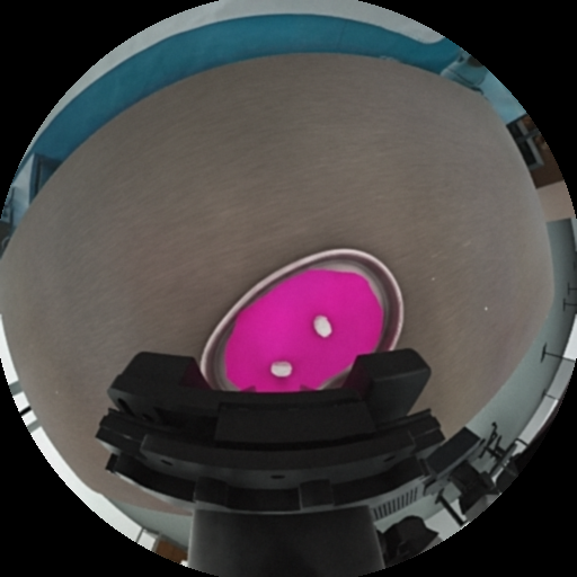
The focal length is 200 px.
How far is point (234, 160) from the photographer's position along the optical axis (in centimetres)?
17.2

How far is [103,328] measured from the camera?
0.546 feet

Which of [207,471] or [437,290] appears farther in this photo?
[437,290]

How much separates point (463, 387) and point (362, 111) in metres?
0.415

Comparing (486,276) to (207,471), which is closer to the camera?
(207,471)

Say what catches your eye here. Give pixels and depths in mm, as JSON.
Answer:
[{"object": "kidney shaped tray", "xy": [382, 289], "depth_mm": 183}]

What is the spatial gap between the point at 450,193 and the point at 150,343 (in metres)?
0.402

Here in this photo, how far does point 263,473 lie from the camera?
2.2cm

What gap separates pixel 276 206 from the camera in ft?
0.580

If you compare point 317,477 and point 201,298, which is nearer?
point 317,477

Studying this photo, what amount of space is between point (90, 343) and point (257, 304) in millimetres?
230

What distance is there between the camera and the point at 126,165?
0.529ft

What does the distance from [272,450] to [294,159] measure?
21.6 centimetres

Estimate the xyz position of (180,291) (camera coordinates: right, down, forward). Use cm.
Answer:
(-10.1, 0.3, 17.3)

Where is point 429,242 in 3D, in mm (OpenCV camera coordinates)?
(161, -52, 190)

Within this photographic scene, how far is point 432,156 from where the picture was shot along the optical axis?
0.616 ft

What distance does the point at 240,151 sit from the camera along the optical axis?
17.2cm

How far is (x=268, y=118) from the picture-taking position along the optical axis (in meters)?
0.172
